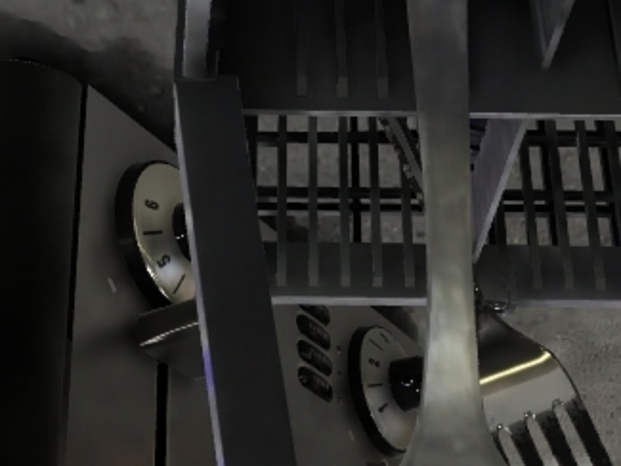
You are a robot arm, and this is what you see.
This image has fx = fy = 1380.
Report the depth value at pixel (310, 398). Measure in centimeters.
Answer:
47.8
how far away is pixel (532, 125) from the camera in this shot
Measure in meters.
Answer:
0.464
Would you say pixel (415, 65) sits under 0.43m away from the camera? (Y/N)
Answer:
Y
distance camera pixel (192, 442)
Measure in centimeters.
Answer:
40.6
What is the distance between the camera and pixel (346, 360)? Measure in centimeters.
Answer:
51.2
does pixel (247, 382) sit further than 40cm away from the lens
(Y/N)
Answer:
N
